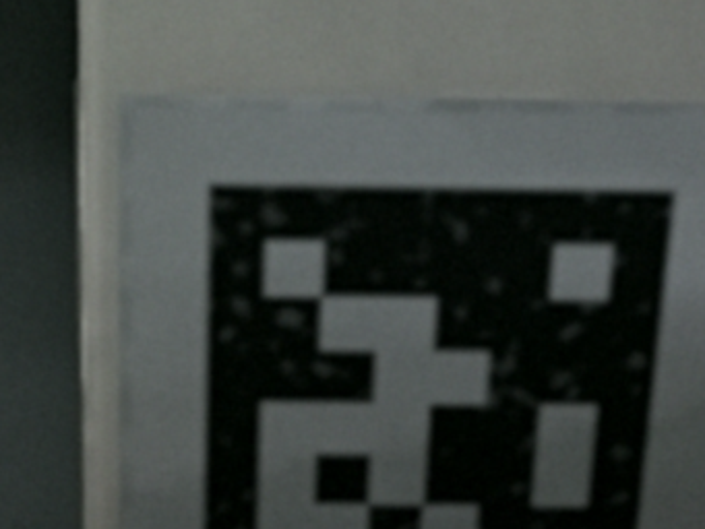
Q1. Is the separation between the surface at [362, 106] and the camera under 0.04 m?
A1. no

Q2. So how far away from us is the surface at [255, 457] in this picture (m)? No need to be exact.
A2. about 0.06 m

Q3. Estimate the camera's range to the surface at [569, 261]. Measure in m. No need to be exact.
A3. about 0.06 m

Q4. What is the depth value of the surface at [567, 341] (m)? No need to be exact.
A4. about 0.06 m

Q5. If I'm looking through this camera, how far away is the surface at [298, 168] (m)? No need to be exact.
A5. about 0.05 m

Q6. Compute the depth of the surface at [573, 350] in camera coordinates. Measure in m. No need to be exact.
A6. about 0.06 m

